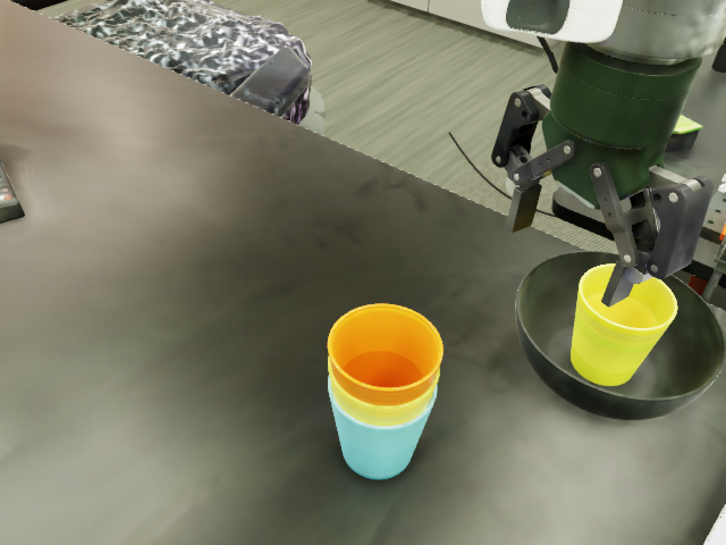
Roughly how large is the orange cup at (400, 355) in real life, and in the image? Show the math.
Actual span ≈ 7.6 cm
Edges: (328, 355), (442, 355)
Span in pixels = 442 − 328 = 114 px
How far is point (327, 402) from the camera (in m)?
0.59
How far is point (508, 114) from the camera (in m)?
0.48
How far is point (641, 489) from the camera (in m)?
0.54
